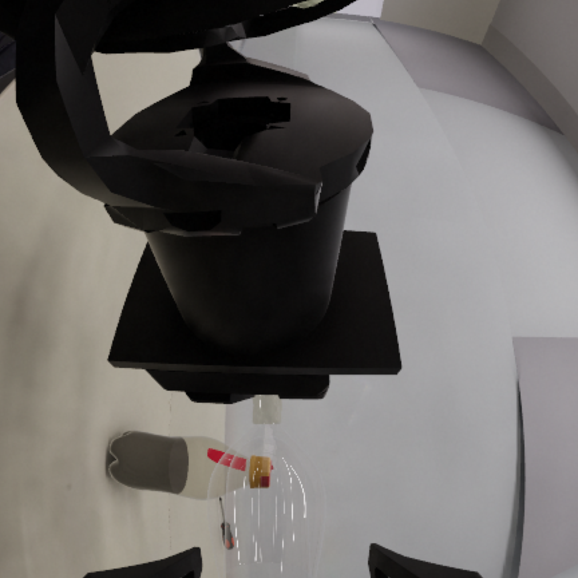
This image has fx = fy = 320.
Tell me how to nudge the arm so it's aiming right at pixel (23, 262). left: 16.9 cm and up: 16.3 cm
Gripper needs to face the bottle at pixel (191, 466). What's the shift across and up/down? left: 8.1 cm and up: 1.1 cm
Pixel (97, 266), left or right of the fingertips, and how much? left: 16.9 cm
Project the fingertip-to-bottle vector onto the approach axis: how long is it? 10.6 cm
Which way and how far, horizontally and vertically, to line the fingers up with pixel (47, 438)? left: 17.0 cm and up: 4.4 cm
Give the along-axis distance from the fingertip plane to pixel (47, 438). 3.3 cm
